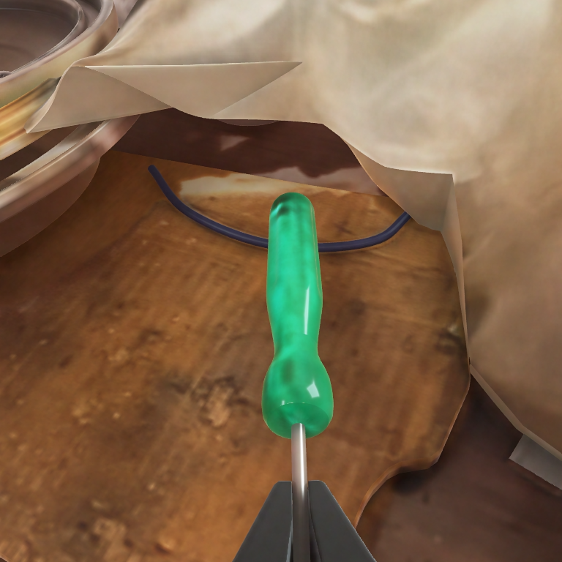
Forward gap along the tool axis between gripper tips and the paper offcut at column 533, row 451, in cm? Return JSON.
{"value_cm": 5.9}

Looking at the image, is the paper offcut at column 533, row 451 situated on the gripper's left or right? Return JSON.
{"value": "right"}

